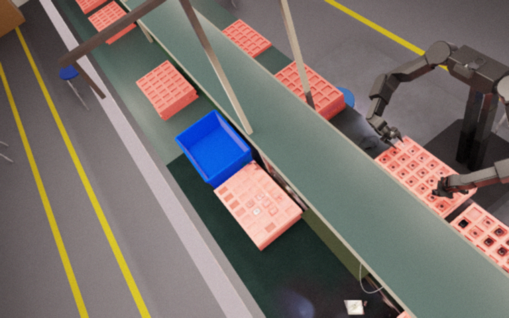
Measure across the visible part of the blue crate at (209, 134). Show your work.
True size ~ 35.9 cm
Opposite edges: (193, 164), (236, 132)
Size in pixels = sqrt((236 - 193)**2 + (164 - 132)**2) = 54 px
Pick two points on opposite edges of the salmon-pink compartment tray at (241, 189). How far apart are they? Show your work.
True size ~ 32.8 cm
Opposite edges: (236, 219), (278, 185)
Size in pixels = sqrt((278 - 236)**2 + (219 - 185)**2) = 54 px
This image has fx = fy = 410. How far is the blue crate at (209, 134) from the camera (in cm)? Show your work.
Depth = focal length * true size / size in pixels = 410 * 35.9 / 54 = 272.6 cm
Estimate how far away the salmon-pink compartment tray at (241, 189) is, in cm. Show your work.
Depth = focal length * true size / size in pixels = 410 * 32.8 / 54 = 249.0 cm
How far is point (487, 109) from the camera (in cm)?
226.2
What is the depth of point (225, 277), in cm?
108.1
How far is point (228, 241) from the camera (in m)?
2.467
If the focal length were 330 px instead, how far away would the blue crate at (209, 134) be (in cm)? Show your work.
Depth = focal length * true size / size in pixels = 330 * 35.9 / 54 = 219.4 cm
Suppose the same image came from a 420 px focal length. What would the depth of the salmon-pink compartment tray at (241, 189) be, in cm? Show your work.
Depth = focal length * true size / size in pixels = 420 * 32.8 / 54 = 255.1 cm
